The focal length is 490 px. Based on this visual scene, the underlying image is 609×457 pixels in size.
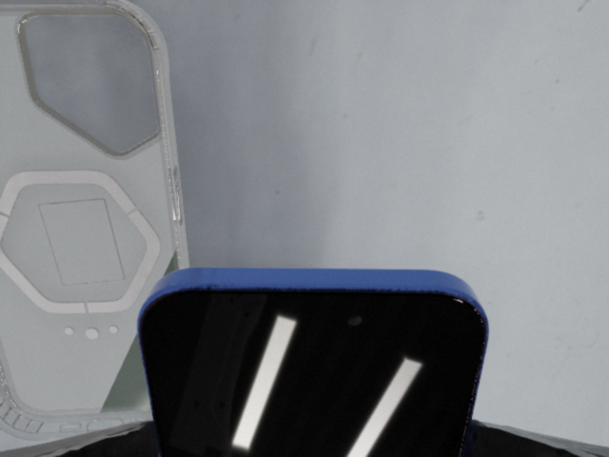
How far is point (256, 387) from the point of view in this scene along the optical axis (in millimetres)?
104

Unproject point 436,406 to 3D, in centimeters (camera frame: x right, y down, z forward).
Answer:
(2.8, 3.8, 10.5)

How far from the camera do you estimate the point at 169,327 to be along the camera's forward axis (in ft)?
0.319

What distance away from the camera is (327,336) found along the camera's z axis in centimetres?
9.7

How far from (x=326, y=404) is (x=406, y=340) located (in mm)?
24

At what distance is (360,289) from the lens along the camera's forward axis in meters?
0.093

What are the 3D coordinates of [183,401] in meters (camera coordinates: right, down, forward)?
(-0.026, 0.037, 0.106)

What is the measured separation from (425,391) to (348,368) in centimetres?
1.8

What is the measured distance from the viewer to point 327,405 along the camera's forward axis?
0.106m

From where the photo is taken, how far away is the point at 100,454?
3.21 inches

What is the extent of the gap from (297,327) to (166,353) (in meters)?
0.028

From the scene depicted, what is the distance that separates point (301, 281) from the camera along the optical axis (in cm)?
9.4

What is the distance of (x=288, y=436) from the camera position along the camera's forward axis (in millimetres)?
110

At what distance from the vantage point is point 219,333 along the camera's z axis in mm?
98

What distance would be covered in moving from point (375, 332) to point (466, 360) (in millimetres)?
20

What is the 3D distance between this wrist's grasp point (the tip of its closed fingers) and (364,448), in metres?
0.015

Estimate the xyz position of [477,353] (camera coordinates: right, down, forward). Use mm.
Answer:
(35, 25, 98)

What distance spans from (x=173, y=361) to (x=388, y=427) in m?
0.049

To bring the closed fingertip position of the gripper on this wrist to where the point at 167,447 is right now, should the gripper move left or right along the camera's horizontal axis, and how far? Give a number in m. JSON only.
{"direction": "left", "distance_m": 0.033}

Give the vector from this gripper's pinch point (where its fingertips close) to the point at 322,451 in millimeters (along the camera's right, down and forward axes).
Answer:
(3, 9, 2)
